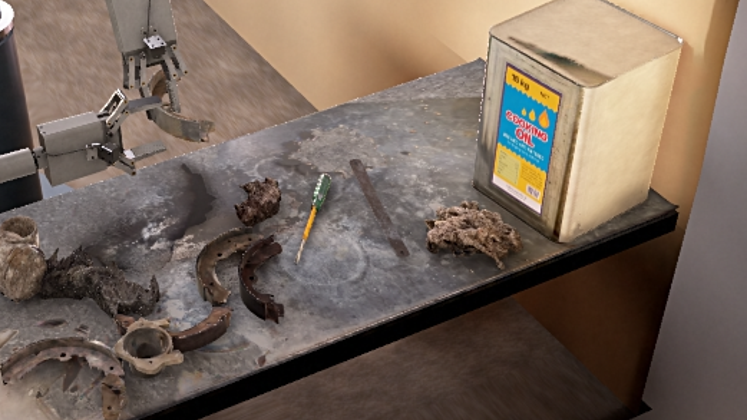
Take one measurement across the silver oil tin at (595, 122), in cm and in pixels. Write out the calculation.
True span ≈ 32.3 cm
Opposite edges: (481, 96), (660, 138)
Span in pixels = √((660 − 481)² + (138 − 96)²) = 184 px
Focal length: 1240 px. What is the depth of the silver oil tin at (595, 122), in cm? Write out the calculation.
Distance = focal length × true span ÷ span in pixels = 1240 × 32.3 ÷ 184 = 217.7 cm
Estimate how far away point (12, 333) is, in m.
2.118
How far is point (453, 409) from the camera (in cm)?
265.1
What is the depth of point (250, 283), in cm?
215.4
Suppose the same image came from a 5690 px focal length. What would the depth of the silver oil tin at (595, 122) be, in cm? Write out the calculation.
Distance = focal length × true span ÷ span in pixels = 5690 × 32.3 ÷ 184 = 998.8 cm
